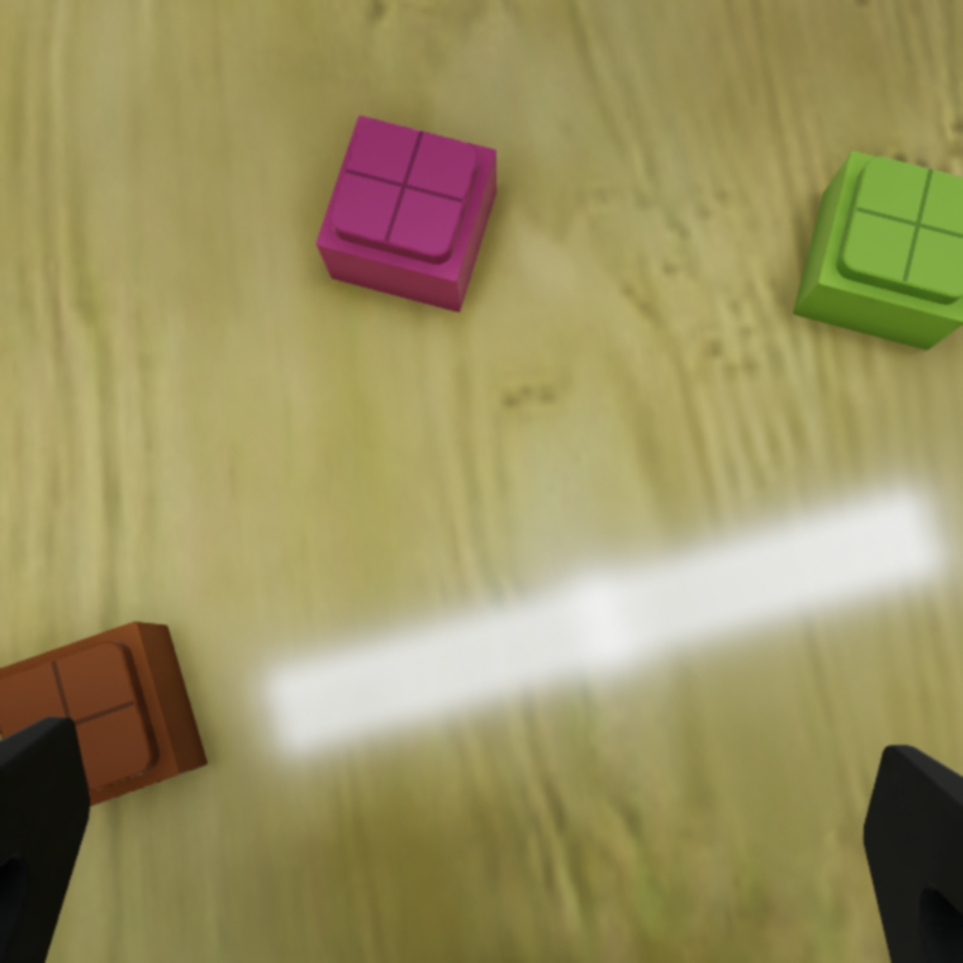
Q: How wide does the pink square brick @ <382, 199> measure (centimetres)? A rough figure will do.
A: 4 centimetres
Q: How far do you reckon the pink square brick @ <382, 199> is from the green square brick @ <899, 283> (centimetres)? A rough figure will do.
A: 11 centimetres
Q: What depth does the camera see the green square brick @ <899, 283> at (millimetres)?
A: 207 millimetres
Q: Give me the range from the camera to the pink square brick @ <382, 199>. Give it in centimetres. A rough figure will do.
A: 21 centimetres
